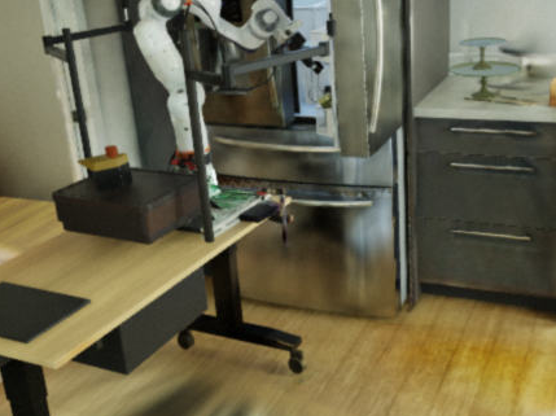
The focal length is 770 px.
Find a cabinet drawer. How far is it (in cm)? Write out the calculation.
Position in the image: (440, 197)
Endpoints: (493, 223), (498, 155)
Size in the image = sqrt((498 - 493)^2 + (223 - 155)^2) = 68 px
Real size: about 30.0 cm
Depth = focal length * real size / size in the image = 770 * 30.0 / 68 = 339.7 cm
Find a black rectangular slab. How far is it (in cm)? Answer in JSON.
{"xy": [16, 305], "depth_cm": 211.6}
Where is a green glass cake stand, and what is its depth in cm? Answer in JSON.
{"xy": [462, 70], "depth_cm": 326.2}
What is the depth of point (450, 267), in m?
3.43
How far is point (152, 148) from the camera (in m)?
3.70
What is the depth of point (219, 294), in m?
3.05
